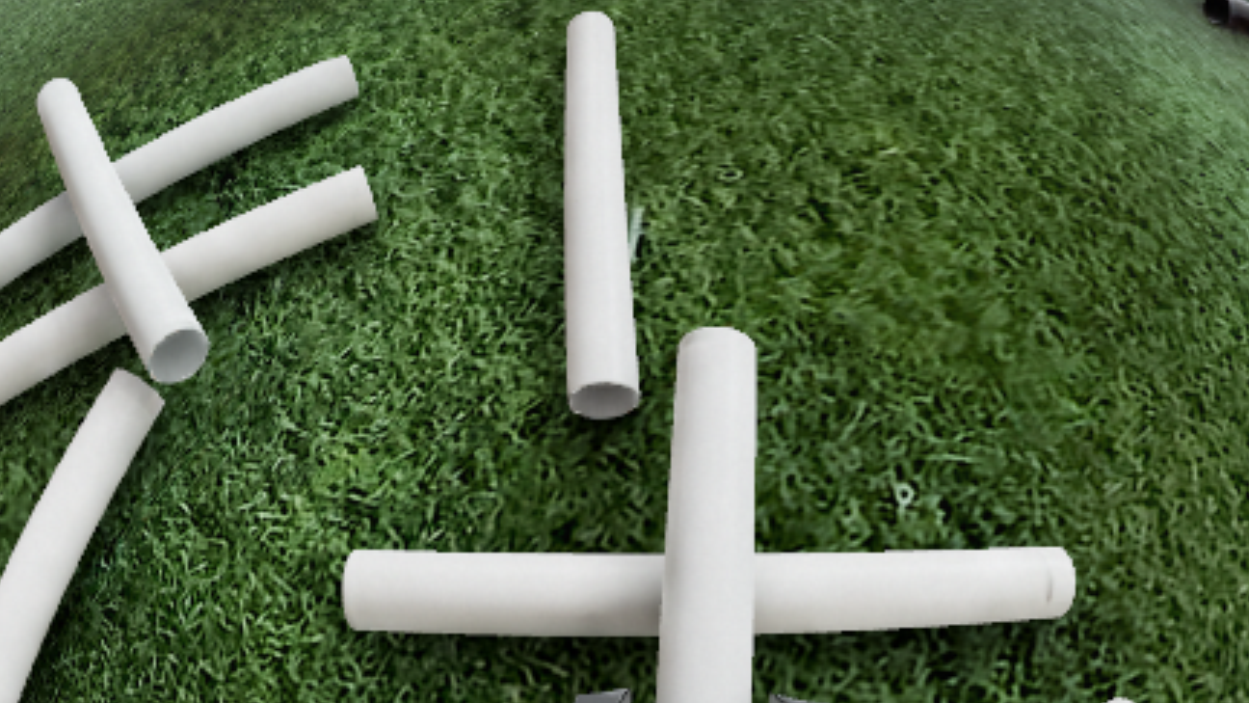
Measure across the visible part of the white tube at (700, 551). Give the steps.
Actual size ≈ 2.9 cm
Edge pixels: (665, 550), (754, 555)
Size in pixels = √((754 − 665)² + (555 − 550)²) = 89 px
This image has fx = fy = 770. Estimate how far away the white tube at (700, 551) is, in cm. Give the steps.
Depth = focal length × actual size ÷ size in pixels = 770 × 2.9 ÷ 89 = 25.1 cm
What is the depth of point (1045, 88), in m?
0.504
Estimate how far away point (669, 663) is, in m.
0.227
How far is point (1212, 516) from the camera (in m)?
0.339
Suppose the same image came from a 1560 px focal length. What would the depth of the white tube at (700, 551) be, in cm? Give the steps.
Depth = focal length × actual size ÷ size in pixels = 1560 × 2.9 ÷ 89 = 50.8 cm
